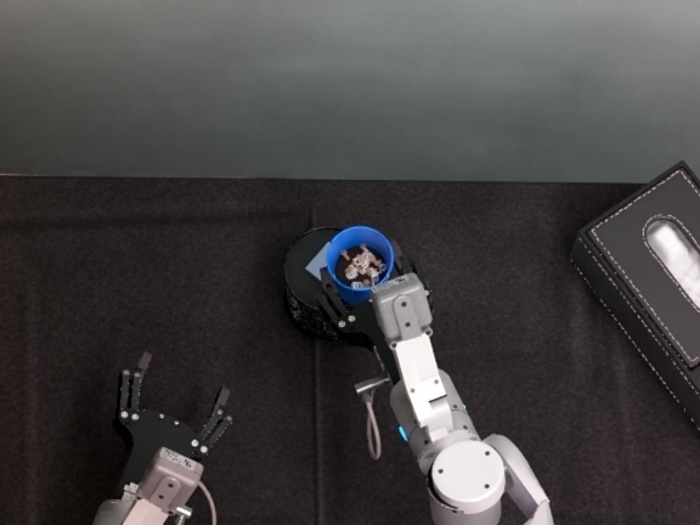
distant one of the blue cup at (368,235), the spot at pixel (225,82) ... The spot at pixel (225,82)
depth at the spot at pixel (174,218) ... 8 feet
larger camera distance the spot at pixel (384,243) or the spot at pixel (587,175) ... The spot at pixel (587,175)
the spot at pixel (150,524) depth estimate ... 7 feet
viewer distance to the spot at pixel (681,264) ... 7 feet
